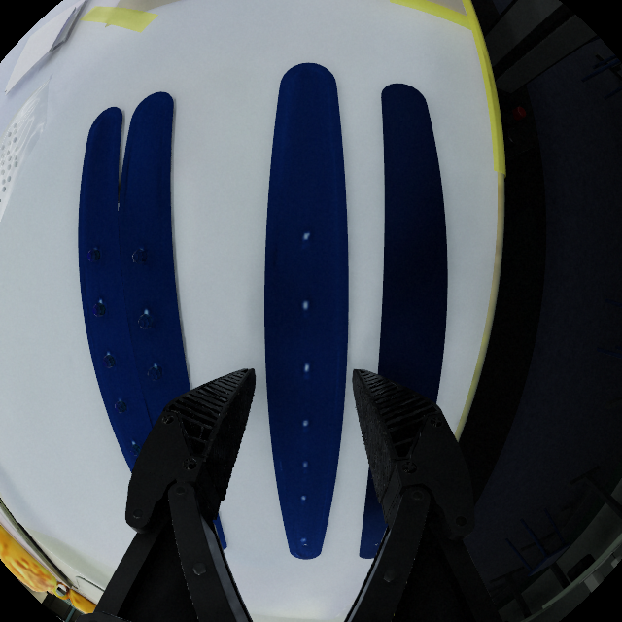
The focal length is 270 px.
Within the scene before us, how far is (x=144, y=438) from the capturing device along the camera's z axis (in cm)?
16.6

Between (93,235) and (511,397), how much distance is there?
1439mm

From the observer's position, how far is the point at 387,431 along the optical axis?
0.086 metres

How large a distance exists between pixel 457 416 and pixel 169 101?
284mm

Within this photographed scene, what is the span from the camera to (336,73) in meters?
0.121

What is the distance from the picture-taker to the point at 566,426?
1.047 m

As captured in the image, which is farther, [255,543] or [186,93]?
[255,543]

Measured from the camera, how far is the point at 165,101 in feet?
0.398

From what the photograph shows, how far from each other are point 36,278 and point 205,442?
217mm

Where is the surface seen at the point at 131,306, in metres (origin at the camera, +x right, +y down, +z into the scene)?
(-0.112, -0.003, 0.147)

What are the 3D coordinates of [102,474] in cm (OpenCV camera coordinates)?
(-20.8, 16.4, 18.3)

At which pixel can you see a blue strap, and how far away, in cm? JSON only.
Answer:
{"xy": [305, 203], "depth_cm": 13.5}

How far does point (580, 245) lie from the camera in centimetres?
84.8

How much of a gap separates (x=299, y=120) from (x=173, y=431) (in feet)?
0.522

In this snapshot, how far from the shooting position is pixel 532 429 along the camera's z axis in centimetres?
103.7

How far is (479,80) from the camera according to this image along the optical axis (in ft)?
0.382

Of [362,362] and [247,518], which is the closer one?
[362,362]

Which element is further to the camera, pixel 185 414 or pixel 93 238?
pixel 93 238
